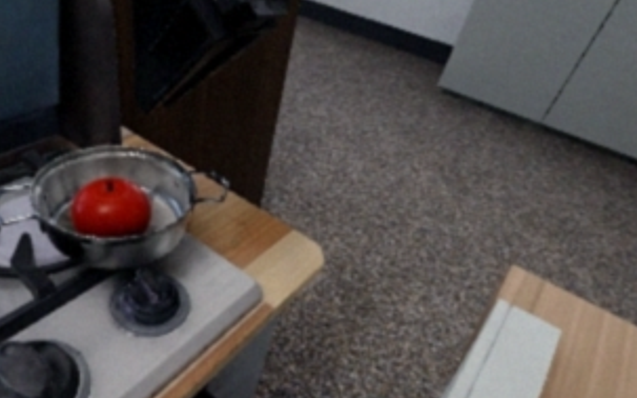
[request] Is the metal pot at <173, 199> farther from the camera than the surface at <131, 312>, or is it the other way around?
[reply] The metal pot at <173, 199> is the more distant one.
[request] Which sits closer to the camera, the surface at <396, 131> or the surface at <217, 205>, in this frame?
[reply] Going with the surface at <217, 205>.
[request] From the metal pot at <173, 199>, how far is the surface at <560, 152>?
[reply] Roughly 197.3 cm in a straight line.
